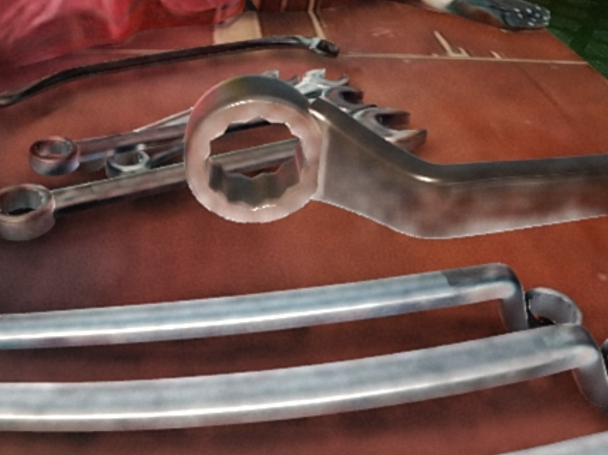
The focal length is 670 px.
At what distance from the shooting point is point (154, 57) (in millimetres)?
309

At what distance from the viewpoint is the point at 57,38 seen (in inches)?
12.40

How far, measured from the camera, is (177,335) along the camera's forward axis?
0.16 metres

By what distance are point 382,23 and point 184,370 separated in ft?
0.97

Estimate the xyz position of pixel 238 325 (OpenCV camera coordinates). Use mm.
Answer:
(-15, 24, 161)

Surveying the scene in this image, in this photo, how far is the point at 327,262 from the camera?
20.7 centimetres

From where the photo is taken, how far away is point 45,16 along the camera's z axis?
0.30m

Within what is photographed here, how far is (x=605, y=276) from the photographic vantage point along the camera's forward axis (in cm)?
20.8

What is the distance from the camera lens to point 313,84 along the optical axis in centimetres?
30.4

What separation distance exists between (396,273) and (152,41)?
0.22 metres

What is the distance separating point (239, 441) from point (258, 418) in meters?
0.01

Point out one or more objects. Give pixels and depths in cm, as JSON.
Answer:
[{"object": "large combination wrench", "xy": [150, 182], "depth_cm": 22.3}, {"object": "dark offset ring wrench", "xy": [423, 190], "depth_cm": 10.1}]

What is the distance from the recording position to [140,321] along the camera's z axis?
161 mm

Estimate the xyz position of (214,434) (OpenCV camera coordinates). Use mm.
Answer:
(-19, 48, 150)
